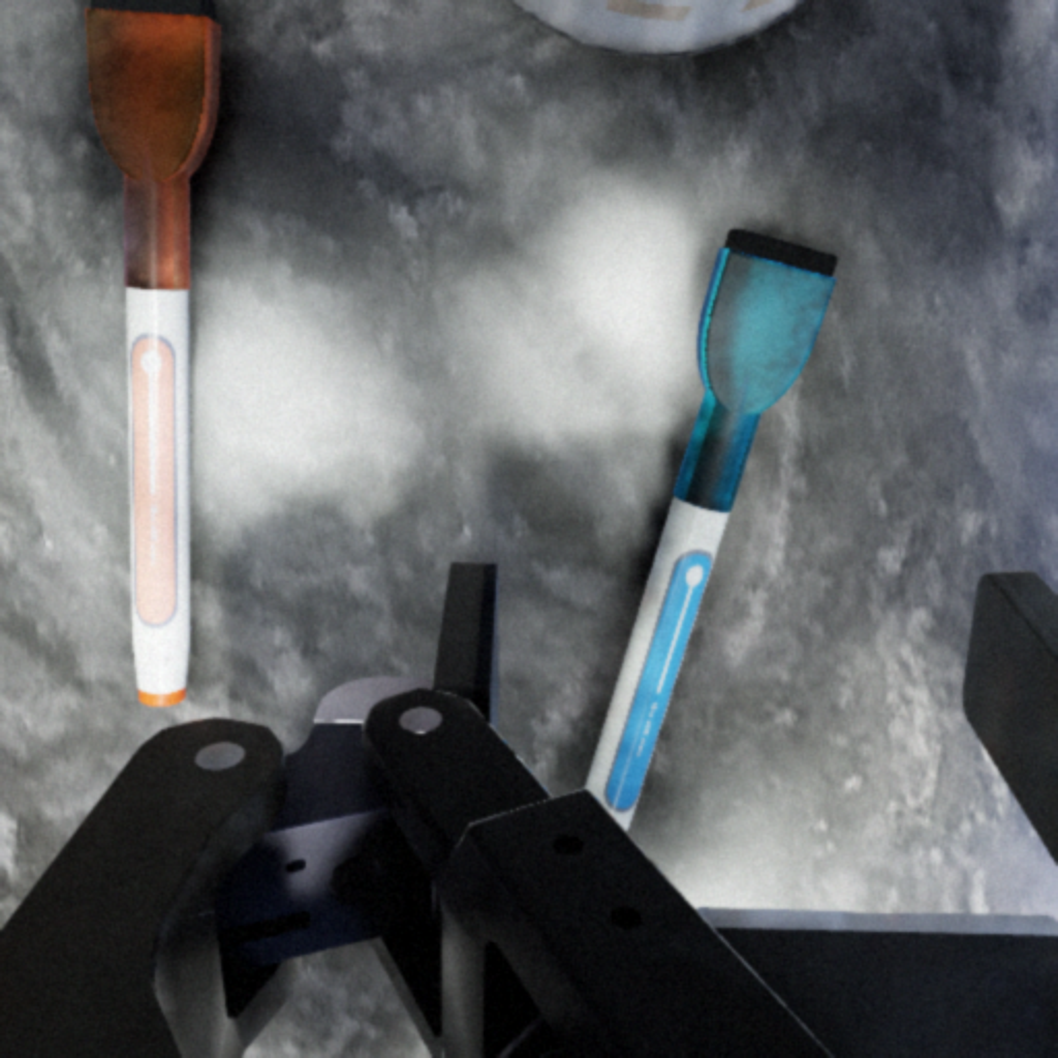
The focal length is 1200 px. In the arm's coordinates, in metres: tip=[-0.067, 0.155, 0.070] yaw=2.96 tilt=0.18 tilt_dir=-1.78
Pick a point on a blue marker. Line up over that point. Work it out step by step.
Blue marker: at (660, 639)
Where the gripper would land: (690, 551)
Gap right in the picture ~ -0.005 m
Gap up in the picture ~ -0.016 m
Picture right, in the arm's axes = (cos(yaw), sin(yaw)) = (cos(2.96), sin(2.96)) = (-0.984, 0.181)
Picture up, in the arm's axes = (-sin(yaw), cos(yaw)) = (-0.181, -0.984)
Move = gap right * picture right + gap up * picture up = -0.005 * (-0.984, 0.181) + (-0.016) * (-0.181, -0.984) = (0.008, 0.015) m
New position = tip + move = (-0.067, 0.155) + (0.008, 0.015) = (-0.059, 0.170) m
Length of the move = sqrt(0.008**2 + 0.015**2) = 0.017 m
Lined up before moving (within 0.02 m)? 0.017 < 0.02, so yes
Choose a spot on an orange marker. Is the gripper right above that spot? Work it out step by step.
Orange marker: at (153, 631)
Where the gripper would land: (690, 551)
Gap right in the picture ~ -0.093 m
Gap up in the picture ~ -0.015 m
Picture right, in the arm's axes = (cos(yaw), sin(yaw)) = (cos(2.96), sin(2.96)) = (-0.984, 0.181)
Picture up, in the arm's axes = (-sin(yaw), cos(yaw)) = (-0.181, -0.984)
Move = gap right * picture right + gap up * picture up = -0.093 * (-0.984, 0.181) + (-0.015) * (-0.181, -0.984) = (0.094, -0.002) m
New position = tip + move = (-0.067, 0.155) + (0.094, -0.002) = (0.027, 0.153) m
Length of the move = sqrt(0.094**2 + (-0.002)**2) = 0.094 m
Lined up (within 0.02 m)? 0.094 >= 0.02, so no
